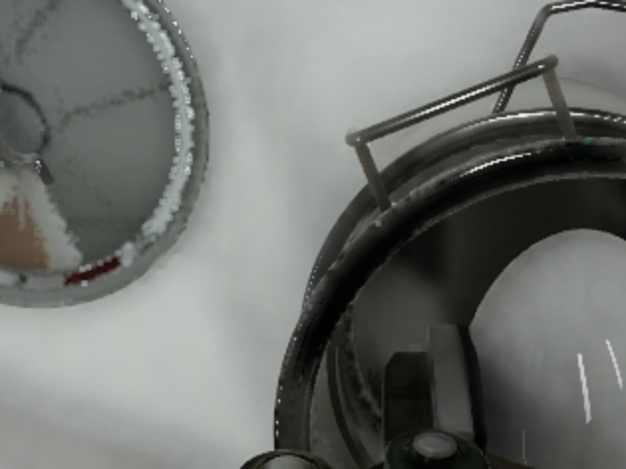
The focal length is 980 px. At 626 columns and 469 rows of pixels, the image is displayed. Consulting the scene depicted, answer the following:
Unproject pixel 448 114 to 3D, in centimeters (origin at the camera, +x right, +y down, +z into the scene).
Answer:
(2.9, -2.6, 20.9)

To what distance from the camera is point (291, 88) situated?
243 millimetres

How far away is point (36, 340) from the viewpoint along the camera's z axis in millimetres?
276

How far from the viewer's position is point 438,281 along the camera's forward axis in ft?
0.64

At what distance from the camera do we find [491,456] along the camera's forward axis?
0.491ft

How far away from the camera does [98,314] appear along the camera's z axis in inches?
10.64

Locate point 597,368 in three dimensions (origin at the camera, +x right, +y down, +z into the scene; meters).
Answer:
(0.041, 0.019, 0.139)

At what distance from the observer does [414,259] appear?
0.19 m

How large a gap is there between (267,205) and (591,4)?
0.11 m

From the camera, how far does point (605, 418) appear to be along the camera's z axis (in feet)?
0.45

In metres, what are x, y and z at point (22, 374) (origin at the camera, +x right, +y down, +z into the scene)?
(-0.080, 0.039, 0.280)

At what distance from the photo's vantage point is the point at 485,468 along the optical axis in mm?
118

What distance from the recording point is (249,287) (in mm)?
260

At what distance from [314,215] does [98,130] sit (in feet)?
0.19

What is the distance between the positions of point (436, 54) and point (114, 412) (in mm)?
133
